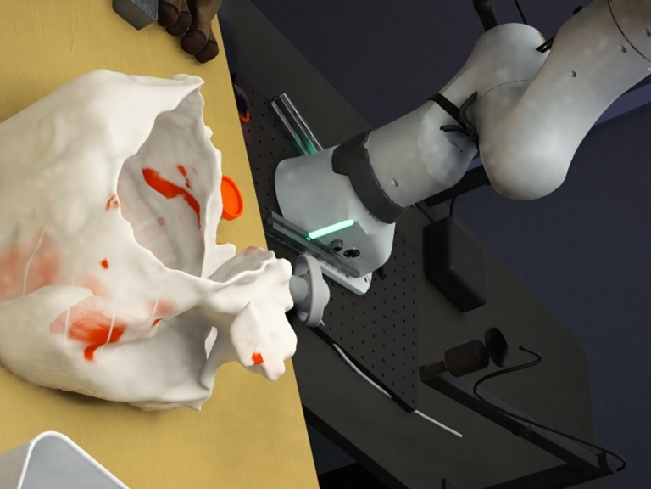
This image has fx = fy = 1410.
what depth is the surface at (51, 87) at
4.7 ft
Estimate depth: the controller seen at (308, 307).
5.9 ft
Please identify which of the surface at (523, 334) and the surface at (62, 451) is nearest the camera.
The surface at (62, 451)
